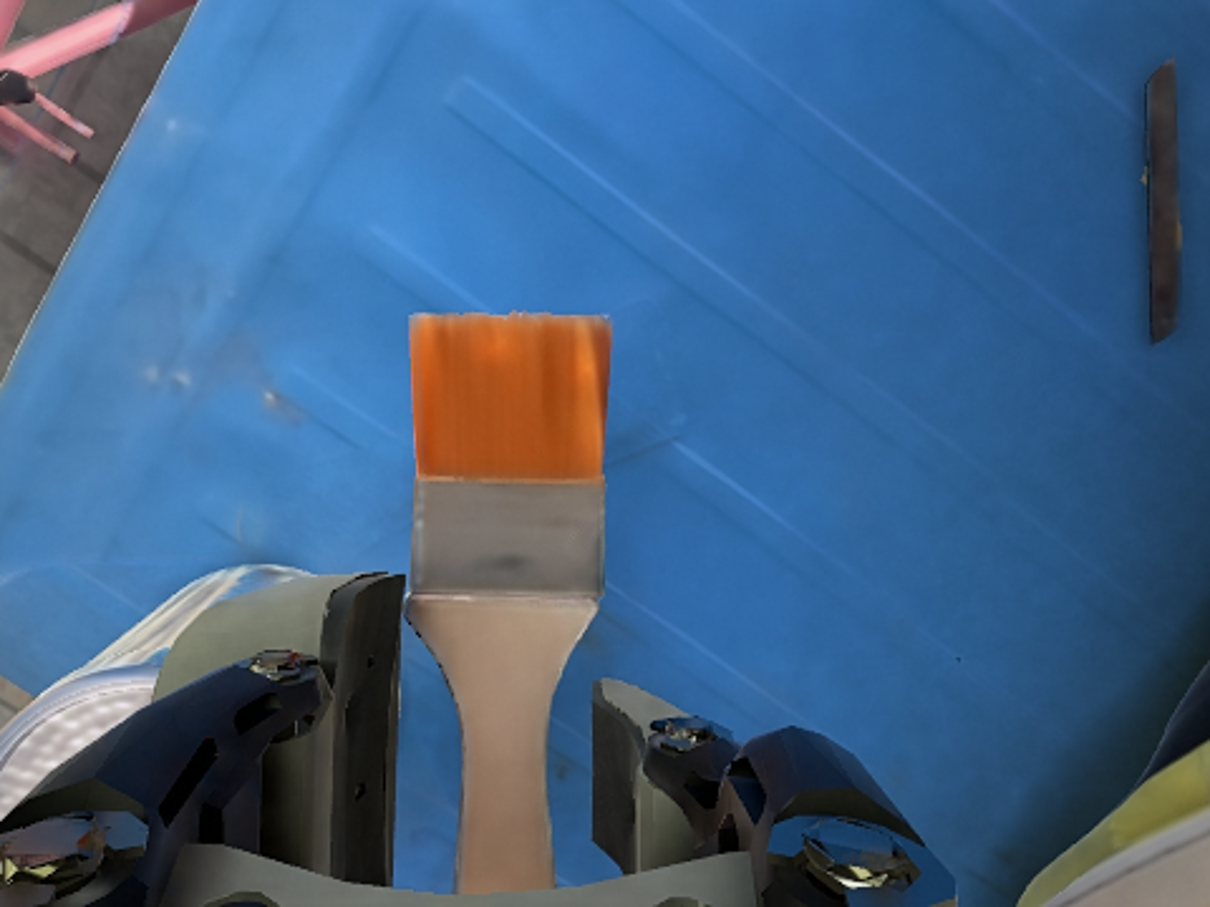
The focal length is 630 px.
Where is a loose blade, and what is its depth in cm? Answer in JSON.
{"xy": [1158, 81], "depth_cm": 17.6}
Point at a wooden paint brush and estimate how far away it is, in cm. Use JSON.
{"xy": [512, 555], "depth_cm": 10.4}
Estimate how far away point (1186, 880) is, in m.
0.158
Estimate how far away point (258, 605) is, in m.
0.078
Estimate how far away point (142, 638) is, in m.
0.151
